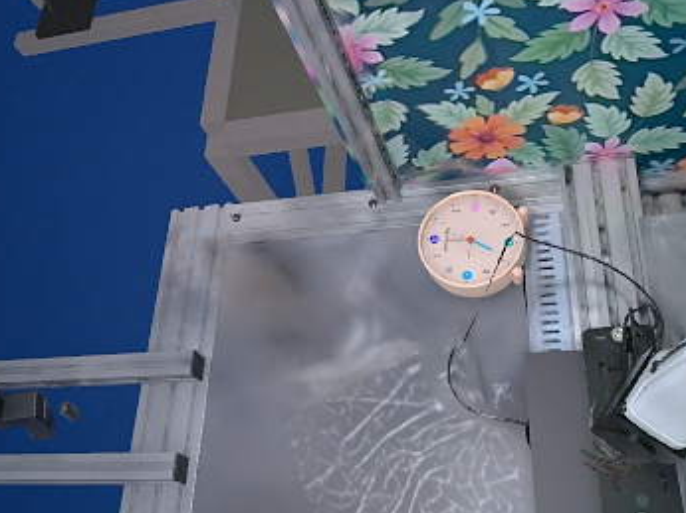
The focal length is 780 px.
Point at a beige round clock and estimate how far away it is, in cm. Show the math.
Location: (464, 250)
Edges: (472, 190), (472, 297)
Apparent size = 297 − 190 = 107 px
True size ≈ 12.5 cm
Depth = focal length × true size / apparent size = 780 × 12.5 / 107 = 91.1 cm
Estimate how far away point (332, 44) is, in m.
0.721
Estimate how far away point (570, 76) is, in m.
0.803
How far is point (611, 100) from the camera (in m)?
0.833
